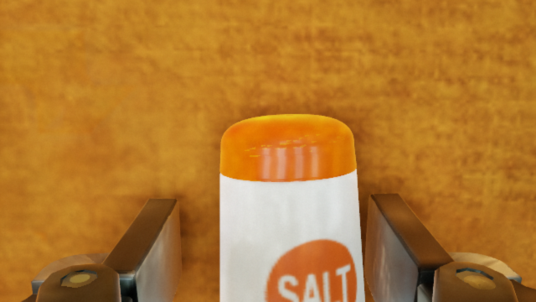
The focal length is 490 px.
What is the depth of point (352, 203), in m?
0.099
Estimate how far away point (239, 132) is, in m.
0.097
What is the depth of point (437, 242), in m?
0.093
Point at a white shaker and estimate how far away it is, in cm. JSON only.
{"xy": [316, 222], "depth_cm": 9.3}
